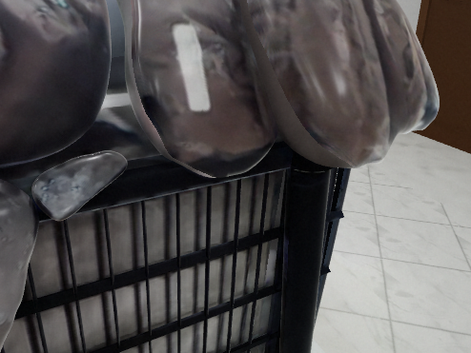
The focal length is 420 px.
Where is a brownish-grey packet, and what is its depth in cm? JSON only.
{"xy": [220, 118], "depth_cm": 21.4}
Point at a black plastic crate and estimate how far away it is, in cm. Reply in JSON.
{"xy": [300, 299], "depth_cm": 29.3}
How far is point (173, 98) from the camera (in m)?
0.201
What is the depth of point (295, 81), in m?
0.206
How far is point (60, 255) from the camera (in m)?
0.228
